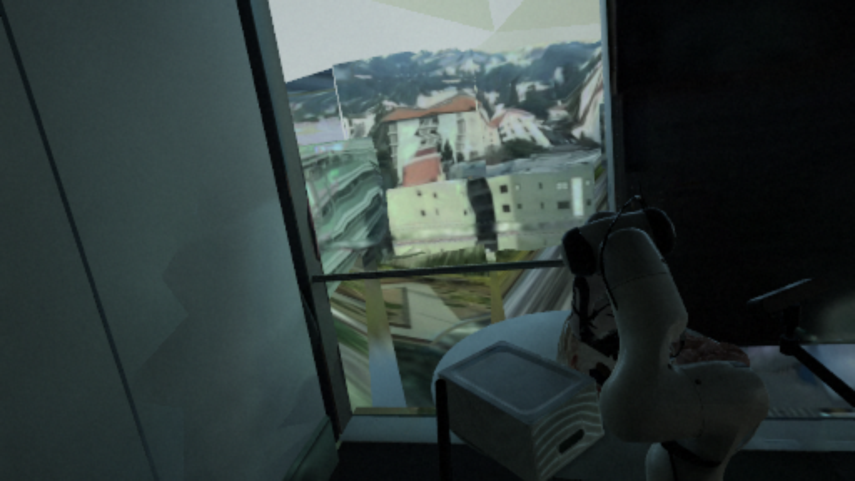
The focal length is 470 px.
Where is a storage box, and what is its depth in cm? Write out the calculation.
Pixel: (490, 386)
Edge pixels: (461, 360), (587, 449)
Size in pixels = √((587 − 461)² + (449 − 360)²) = 154 px
Actual size ≈ 40.5 cm
Depth = focal length × actual size ÷ size in pixels = 470 × 40.5 ÷ 154 = 123.6 cm
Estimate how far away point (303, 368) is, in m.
2.22
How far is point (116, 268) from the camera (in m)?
1.29
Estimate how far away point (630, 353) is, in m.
0.76
